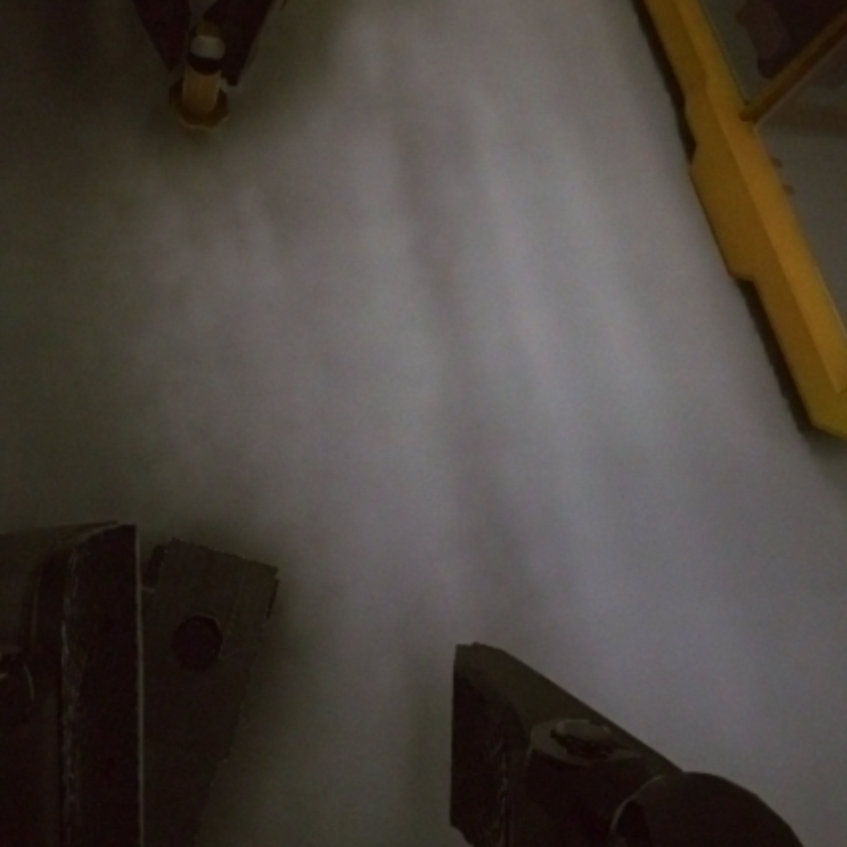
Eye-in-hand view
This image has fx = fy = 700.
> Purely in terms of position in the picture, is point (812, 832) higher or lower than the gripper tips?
Lower
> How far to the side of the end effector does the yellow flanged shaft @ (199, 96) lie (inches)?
Left by 1.3 inches
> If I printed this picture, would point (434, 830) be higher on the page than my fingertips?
No
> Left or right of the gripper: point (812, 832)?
Right
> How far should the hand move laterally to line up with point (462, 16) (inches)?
Right by 2.4 inches
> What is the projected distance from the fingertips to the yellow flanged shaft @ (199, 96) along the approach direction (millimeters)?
About 99 millimeters
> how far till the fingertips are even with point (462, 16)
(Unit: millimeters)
About 189 millimeters
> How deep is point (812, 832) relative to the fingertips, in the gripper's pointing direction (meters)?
About 0.082 meters
